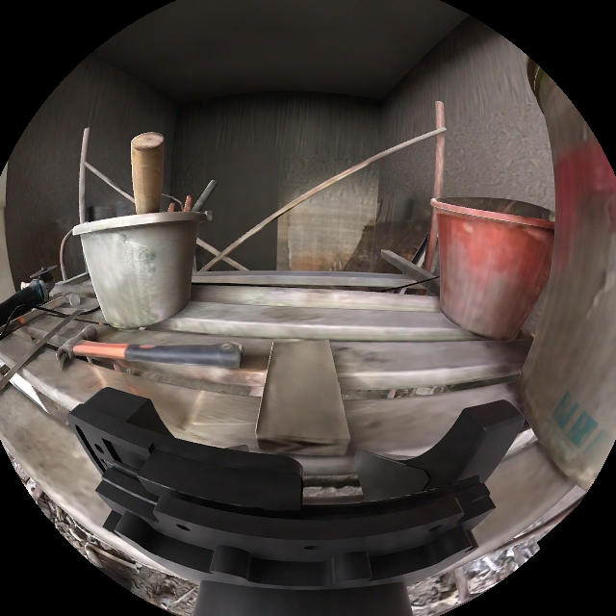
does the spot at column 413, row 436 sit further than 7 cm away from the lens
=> Yes.
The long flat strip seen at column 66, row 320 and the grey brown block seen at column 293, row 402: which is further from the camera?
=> The long flat strip.
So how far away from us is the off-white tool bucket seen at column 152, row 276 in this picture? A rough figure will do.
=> ~26 cm.
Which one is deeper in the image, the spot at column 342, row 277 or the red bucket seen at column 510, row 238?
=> The spot at column 342, row 277.
